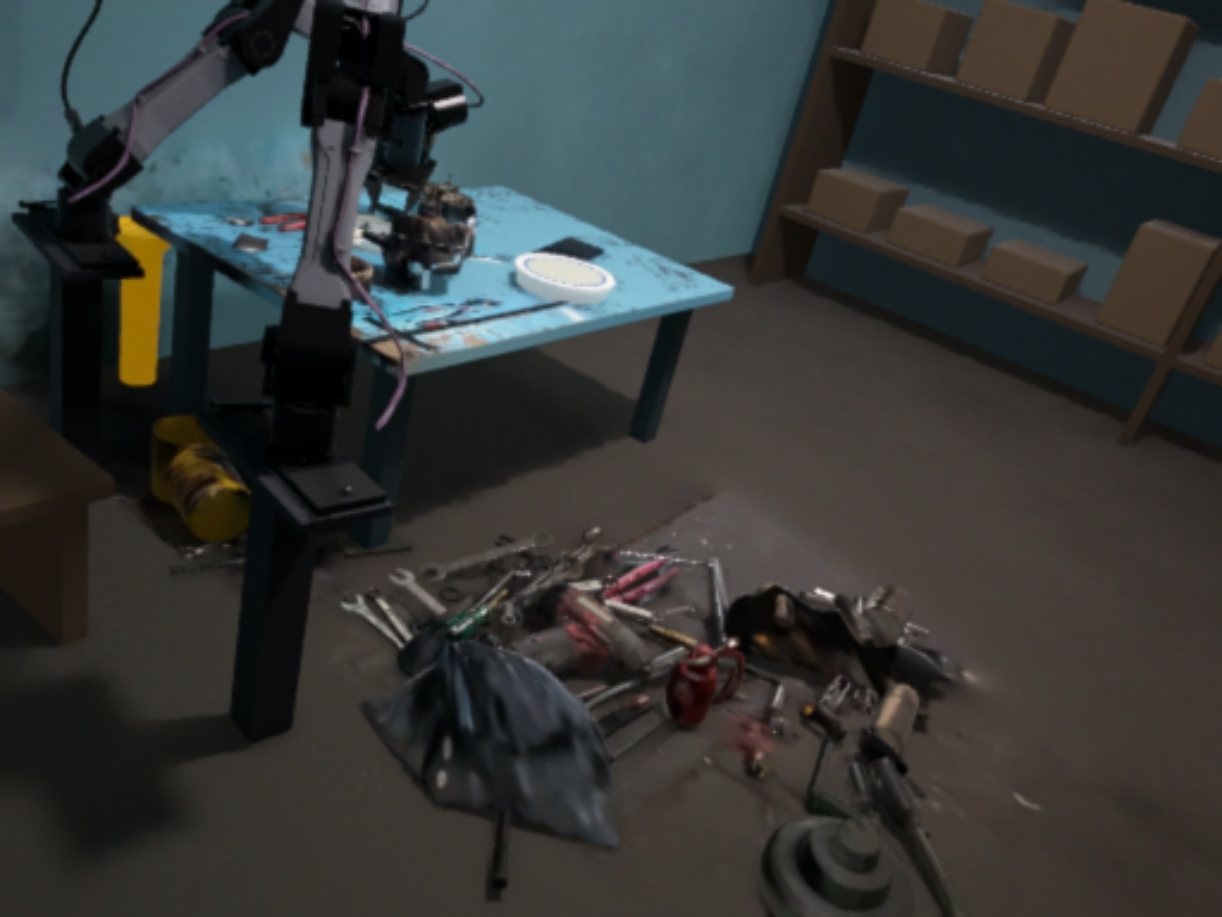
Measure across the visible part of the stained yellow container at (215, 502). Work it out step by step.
Real span ≈ 14.2 cm
Edges: (181, 453), (237, 534)
Span in the image = √((237 - 181)² + (534 - 453)²) = 98 px
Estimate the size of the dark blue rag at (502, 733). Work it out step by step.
Real span ≈ 31.1 cm
Edges: (368, 699), (610, 762)
Span in the image = √((610 - 368)² + (762 - 699)²) = 250 px
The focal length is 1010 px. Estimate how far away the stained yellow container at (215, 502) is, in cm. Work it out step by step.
Depth = focal length · real span / span in the image = 1010 · 14.2 / 98 = 146.3 cm
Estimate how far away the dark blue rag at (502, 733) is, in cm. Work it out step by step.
Depth = focal length · real span / span in the image = 1010 · 31.1 / 250 = 125.6 cm
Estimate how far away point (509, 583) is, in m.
1.47
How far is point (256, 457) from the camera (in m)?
1.00
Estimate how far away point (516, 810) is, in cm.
113.6
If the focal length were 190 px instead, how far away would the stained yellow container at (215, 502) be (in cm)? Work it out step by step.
Depth = focal length · real span / span in the image = 190 · 14.2 / 98 = 27.5 cm
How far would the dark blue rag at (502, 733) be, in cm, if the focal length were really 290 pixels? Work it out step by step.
Depth = focal length · real span / span in the image = 290 · 31.1 / 250 = 36.1 cm
